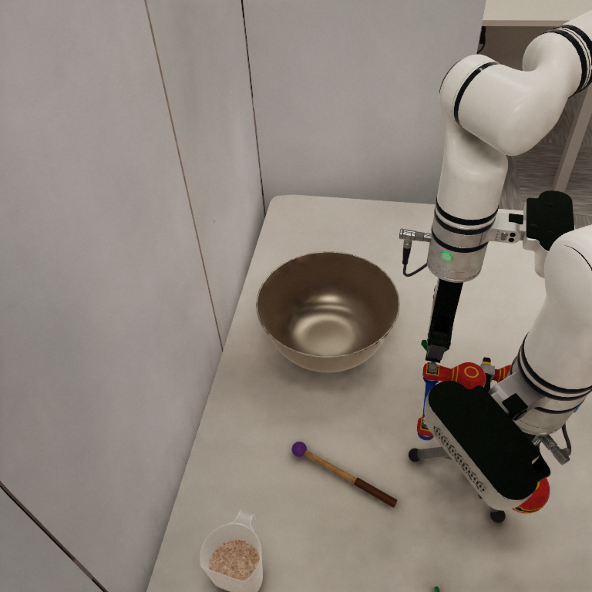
Q: What is the direct line distance between the tripod at (x=416, y=455) and the clear grain cup at (x=225, y=583)? Tell me briefly.
A: About 11.9 inches, straight-line.
Q: So how far away from us is the point at (x=377, y=183) in this picture? Tell me briefly.
A: It's about 49.5 inches away.
Q: I'd like to know the distance between the point at (x=565, y=50) and the mallet at (x=385, y=497). Tell me briefly.
A: Somewhere around 22.3 inches.
Q: which is deeper the metal bowl at (x=335, y=333) or the tripod at (x=416, y=455)
Tell me briefly.
A: My answer is the metal bowl.
Q: Given the point at (x=244, y=327) and the mallet at (x=385, y=497), return the one farther from the camera. Tell me briefly.
A: The point at (x=244, y=327) is the farther one.
Q: Estimate how far from the lens the clear grain cup at (x=225, y=583) is. Tell me briefly.
A: 27.6 inches.
